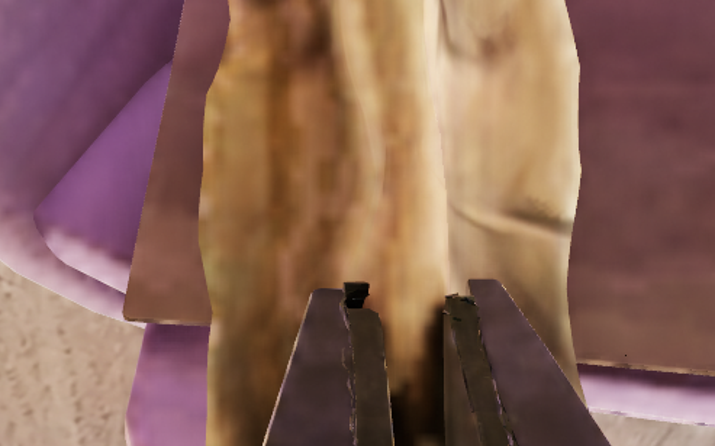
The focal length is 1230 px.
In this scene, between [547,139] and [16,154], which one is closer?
[547,139]

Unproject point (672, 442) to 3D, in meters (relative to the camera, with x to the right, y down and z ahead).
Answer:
(0.105, 0.073, 0.413)

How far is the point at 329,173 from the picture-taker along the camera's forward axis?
0.388ft

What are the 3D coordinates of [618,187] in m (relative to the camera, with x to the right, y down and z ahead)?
(0.038, -0.005, 0.181)

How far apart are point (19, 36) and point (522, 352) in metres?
0.138

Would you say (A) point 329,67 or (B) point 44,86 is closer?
(A) point 329,67

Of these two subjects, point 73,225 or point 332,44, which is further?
point 73,225

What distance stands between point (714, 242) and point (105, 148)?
102 mm

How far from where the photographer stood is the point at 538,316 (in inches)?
4.59

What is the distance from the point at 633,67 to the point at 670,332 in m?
0.046

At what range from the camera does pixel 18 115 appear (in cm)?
20.0

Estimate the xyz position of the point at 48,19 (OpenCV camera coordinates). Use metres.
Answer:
(-0.054, -0.036, 0.213)

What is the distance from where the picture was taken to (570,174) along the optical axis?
121 mm

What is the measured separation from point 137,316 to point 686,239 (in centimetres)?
7.8

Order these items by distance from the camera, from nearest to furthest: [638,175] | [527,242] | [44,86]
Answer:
[527,242]
[638,175]
[44,86]

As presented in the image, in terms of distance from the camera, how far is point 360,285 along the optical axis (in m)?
0.101

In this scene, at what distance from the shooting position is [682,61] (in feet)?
0.634

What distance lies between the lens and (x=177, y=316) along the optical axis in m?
0.167

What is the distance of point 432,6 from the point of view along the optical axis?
114mm

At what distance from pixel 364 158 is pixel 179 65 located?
0.090 m

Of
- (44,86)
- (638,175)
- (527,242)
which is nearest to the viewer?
(527,242)

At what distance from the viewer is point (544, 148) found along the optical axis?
122mm
